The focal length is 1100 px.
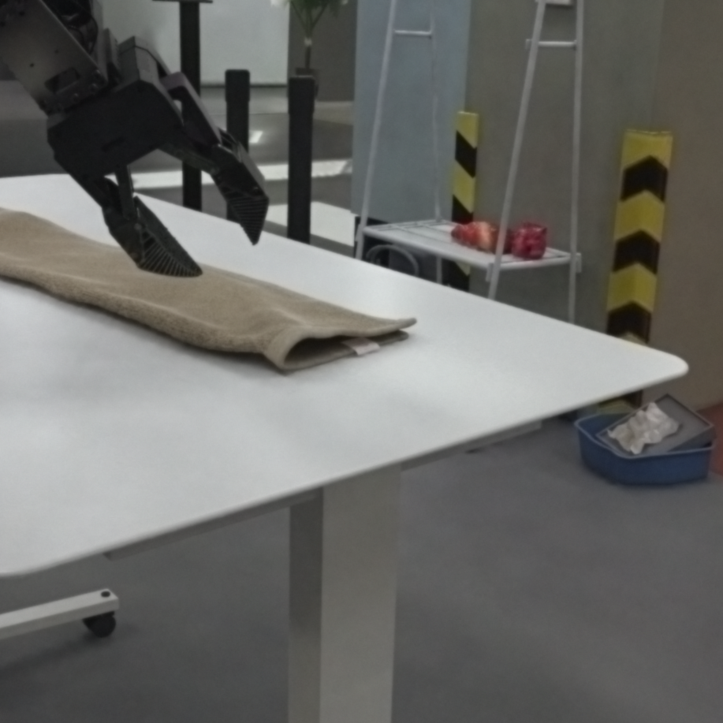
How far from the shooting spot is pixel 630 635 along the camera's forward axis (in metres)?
1.981

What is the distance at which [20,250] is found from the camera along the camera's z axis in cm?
116.5

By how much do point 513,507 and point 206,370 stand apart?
173.2 cm

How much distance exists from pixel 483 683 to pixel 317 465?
49.51 inches

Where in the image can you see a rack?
(490,262)

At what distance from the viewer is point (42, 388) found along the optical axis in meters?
0.795

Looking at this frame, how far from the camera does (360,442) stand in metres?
0.712

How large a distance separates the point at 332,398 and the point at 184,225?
65.8 centimetres

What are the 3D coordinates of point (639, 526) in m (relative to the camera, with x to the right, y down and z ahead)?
(0.609, 0.362, 2.411)

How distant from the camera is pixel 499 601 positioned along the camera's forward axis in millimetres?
2076

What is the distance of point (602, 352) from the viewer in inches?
36.02

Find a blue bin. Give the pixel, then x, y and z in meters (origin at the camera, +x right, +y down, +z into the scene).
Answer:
(613, 460), at (0.599, 0.237, 2.617)

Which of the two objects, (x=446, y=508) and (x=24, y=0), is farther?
(x=446, y=508)

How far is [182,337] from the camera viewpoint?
0.892 metres

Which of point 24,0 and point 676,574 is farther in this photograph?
point 676,574

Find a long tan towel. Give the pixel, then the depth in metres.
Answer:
(199, 305), 0.983 metres

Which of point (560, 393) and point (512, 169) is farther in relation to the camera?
point (512, 169)

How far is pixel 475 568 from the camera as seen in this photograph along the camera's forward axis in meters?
2.197

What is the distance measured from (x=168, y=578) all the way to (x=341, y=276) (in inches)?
45.26

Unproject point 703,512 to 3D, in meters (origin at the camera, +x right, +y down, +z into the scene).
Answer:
(0.777, 0.342, 2.494)
